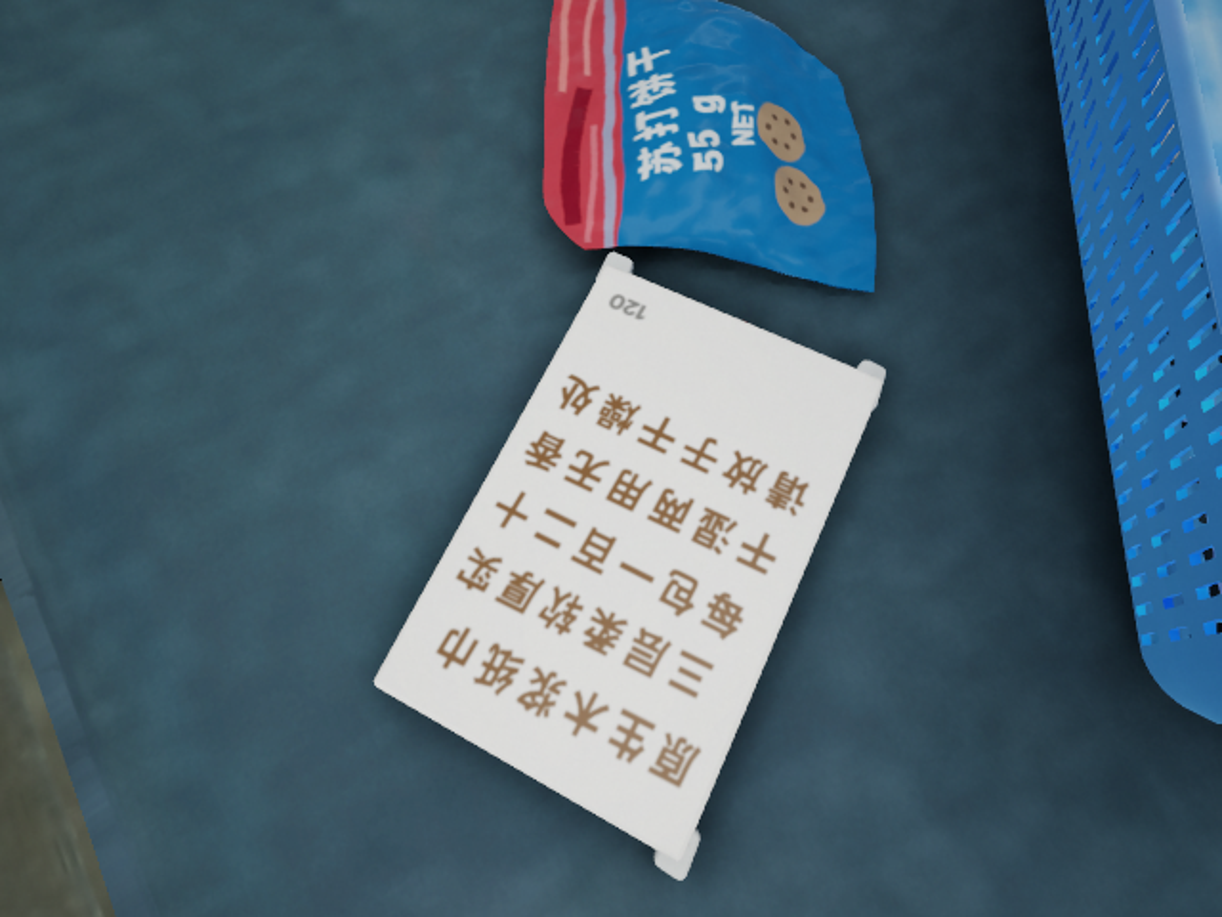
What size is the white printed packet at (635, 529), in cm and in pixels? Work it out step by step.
Actual span ~ 14.4 cm
Opposite edges: (530, 777), (727, 315)
Span in pixels = sqrt((727 - 530)**2 + (777 - 315)**2) = 502 px
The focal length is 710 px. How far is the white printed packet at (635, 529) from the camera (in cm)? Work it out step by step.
Depth = focal length * actual span / span in pixels = 710 * 14.4 / 502 = 20.4 cm
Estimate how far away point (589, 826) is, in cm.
19.7
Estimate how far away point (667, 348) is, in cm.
22.0
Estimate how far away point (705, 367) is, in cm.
21.8
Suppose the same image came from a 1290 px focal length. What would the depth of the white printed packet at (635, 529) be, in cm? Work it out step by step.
Depth = focal length * actual span / span in pixels = 1290 * 14.4 / 502 = 37.0 cm
